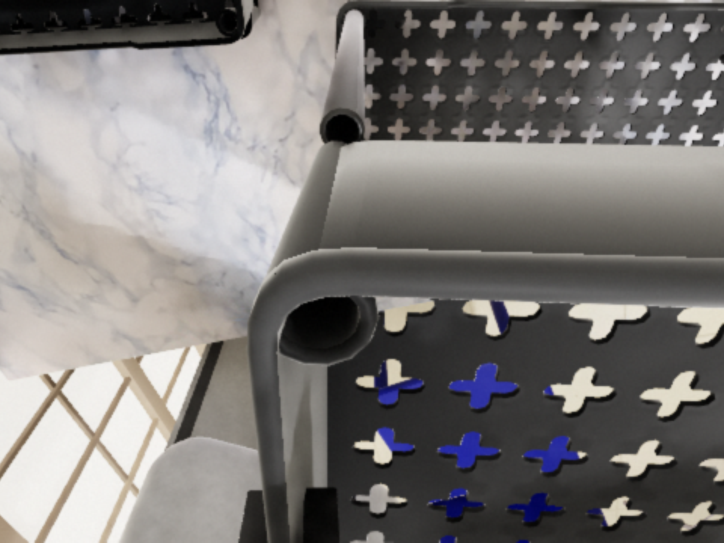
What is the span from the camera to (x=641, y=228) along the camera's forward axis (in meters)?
0.077

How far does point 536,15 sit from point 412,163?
0.357 m

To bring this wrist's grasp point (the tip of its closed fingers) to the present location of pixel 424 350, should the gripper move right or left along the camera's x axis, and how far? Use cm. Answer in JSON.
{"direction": "right", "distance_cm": 3.2}

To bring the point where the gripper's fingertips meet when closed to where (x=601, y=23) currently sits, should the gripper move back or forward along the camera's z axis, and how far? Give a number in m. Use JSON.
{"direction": "forward", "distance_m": 0.275}

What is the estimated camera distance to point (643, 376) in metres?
0.142

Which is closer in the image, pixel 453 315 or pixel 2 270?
pixel 453 315

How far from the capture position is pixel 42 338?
0.632 metres

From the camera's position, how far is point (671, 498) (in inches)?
6.73

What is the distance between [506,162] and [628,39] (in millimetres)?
377

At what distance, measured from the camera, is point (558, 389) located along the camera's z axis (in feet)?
5.450

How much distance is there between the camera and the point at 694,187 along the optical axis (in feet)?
0.302

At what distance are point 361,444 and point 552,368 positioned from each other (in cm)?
177.4

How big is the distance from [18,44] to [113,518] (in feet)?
2.800

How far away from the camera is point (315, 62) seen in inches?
17.96

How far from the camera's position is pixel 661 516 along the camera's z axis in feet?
0.579

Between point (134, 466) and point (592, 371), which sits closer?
point (134, 466)

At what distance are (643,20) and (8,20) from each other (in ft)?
1.578

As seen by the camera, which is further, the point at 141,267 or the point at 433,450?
the point at 141,267

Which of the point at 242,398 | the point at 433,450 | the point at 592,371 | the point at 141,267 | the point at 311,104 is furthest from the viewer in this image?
the point at 592,371

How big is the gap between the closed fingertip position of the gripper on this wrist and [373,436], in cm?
4.3

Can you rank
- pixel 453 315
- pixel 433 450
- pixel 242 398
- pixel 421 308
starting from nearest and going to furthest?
pixel 453 315, pixel 433 450, pixel 242 398, pixel 421 308

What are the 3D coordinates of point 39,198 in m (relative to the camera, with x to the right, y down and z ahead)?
(-0.348, -0.079, 0.526)

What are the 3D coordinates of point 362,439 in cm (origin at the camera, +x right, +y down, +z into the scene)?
(0.0, 5.2, 15.8)

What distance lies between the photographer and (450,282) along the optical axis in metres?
0.062

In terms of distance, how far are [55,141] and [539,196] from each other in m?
0.542

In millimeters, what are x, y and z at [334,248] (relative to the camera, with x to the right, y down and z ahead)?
(-4, -3, 69)

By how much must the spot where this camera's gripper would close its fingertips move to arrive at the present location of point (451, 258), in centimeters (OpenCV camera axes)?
(2.7, -5.8, -5.3)
